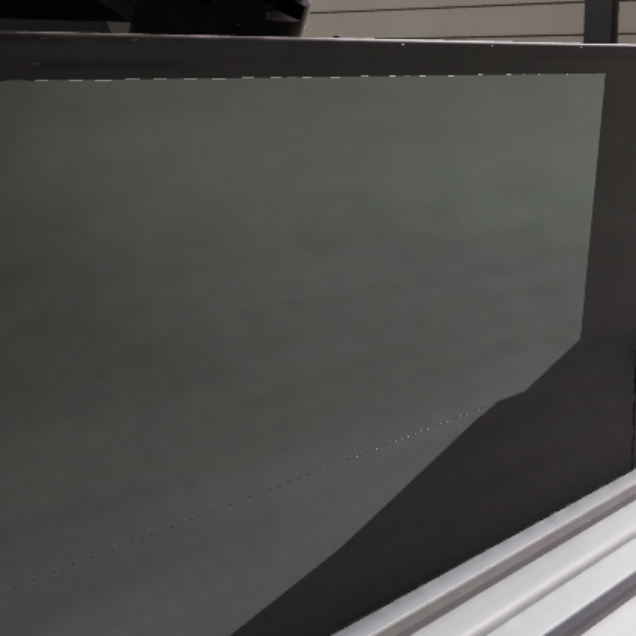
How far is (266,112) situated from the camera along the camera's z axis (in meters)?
0.31

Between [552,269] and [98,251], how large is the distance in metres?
0.20

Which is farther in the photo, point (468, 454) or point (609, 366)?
point (609, 366)

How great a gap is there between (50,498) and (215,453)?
0.05 m

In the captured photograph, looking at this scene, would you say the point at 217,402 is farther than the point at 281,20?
No

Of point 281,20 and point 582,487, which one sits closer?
point 281,20

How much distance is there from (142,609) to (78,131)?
119mm

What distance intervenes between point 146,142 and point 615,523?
0.815ft

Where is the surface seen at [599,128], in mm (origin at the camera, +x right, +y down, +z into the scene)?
(104, -70, 437)

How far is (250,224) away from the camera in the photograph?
30.9cm

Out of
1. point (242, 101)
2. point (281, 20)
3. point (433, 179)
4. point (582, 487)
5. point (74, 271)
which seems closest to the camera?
point (74, 271)

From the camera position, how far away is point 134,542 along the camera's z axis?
0.29 m

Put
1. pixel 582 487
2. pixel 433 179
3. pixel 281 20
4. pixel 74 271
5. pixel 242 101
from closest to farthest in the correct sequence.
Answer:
pixel 74 271 < pixel 242 101 < pixel 433 179 < pixel 281 20 < pixel 582 487

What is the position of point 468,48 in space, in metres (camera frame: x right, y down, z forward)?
(0.047, -0.084, 0.371)

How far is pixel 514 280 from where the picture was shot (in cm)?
40.7

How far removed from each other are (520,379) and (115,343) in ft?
0.60

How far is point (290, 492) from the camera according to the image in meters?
0.33

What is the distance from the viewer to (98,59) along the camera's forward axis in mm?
269

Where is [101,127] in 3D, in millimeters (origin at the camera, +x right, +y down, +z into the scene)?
(-49, -43, 271)

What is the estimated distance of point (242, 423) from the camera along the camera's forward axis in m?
0.32

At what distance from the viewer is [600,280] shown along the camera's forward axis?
1.484 feet

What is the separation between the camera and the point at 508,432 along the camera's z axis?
41.6 centimetres

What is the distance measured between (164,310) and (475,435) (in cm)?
14.8
